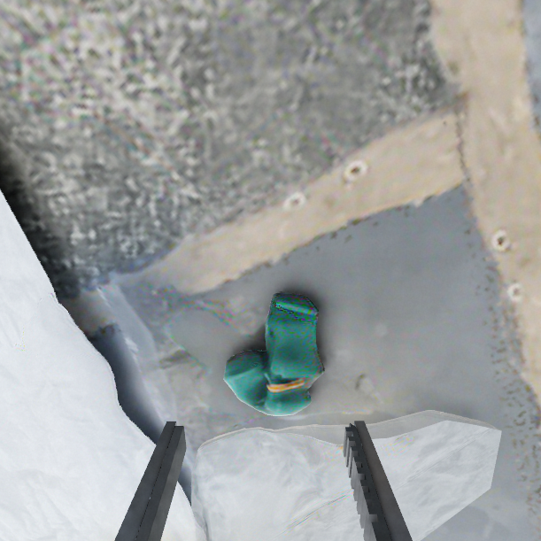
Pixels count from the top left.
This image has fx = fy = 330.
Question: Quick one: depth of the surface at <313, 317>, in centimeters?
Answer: Its depth is about 14.3 cm.

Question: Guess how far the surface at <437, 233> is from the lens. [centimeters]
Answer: Its depth is about 13.8 cm.

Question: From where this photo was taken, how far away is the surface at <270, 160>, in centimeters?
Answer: Maybe 12.8 cm.

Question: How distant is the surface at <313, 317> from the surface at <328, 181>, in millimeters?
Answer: Around 57 mm, point to point.

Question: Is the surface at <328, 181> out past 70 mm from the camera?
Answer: Yes.

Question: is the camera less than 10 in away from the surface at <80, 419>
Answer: Yes.

